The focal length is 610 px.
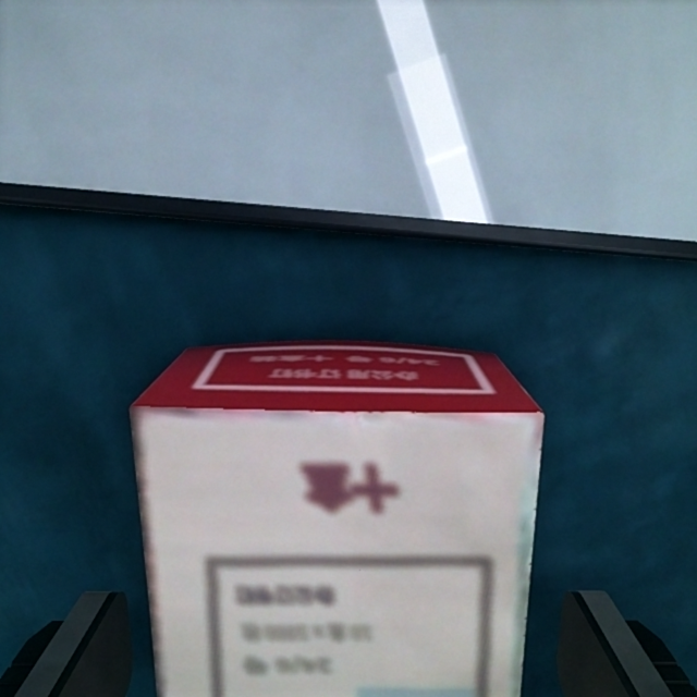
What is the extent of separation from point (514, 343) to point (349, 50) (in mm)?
69

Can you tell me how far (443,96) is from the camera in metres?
0.116

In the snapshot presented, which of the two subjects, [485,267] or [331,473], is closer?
[331,473]

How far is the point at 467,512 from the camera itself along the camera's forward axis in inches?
4.13

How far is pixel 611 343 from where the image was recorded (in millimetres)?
134

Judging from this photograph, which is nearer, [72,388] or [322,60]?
[322,60]

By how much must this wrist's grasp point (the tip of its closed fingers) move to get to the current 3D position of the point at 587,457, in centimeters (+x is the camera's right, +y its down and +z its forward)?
(5.6, -2.9, 1.4)

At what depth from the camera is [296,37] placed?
114mm

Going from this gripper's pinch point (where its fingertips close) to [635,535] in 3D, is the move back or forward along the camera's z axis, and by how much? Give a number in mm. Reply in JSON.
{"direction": "forward", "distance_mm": 19}

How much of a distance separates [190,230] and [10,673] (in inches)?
3.39

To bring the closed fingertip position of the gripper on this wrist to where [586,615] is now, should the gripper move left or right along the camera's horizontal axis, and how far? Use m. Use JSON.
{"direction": "right", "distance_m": 0.043}

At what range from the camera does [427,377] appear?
11.5cm

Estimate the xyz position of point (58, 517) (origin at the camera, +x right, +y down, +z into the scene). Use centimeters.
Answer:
(-6.9, 4.0, 14.4)

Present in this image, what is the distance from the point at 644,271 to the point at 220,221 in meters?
0.089

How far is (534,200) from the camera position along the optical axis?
12.1 cm

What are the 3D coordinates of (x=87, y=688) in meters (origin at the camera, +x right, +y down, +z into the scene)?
(-0.043, 0.057, 0.101)

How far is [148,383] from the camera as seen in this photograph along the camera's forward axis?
136mm

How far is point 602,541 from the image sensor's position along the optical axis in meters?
0.146

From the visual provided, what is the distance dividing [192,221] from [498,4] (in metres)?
0.072

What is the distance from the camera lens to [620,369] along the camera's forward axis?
0.445ft

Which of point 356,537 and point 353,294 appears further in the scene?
point 353,294

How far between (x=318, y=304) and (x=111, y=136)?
5.2 cm

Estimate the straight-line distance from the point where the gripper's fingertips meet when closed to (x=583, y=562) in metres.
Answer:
0.061

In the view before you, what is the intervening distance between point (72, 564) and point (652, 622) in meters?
0.143

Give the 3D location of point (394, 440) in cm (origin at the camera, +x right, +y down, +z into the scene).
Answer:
(0.8, 1.5, 10.2)
